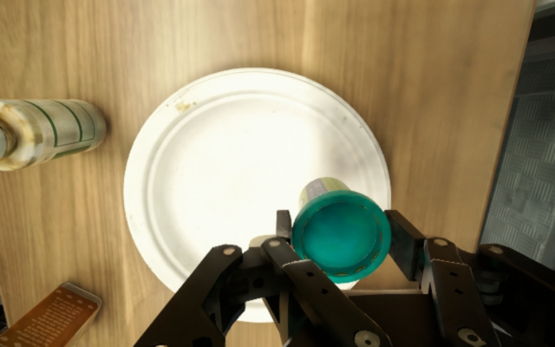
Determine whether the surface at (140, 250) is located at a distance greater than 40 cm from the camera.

no

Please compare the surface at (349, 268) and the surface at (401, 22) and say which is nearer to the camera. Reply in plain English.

Pretty sure it's the surface at (349, 268).

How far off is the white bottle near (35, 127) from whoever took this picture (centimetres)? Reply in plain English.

The white bottle near (35, 127) sits about 16.8 cm away.

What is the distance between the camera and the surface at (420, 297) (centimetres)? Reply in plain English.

Somewhere near 9.0 cm.

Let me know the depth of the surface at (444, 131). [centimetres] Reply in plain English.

The camera is 23.4 cm from the surface at (444, 131).

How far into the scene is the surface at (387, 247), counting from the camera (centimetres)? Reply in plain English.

Roughly 14.7 cm from the viewpoint.

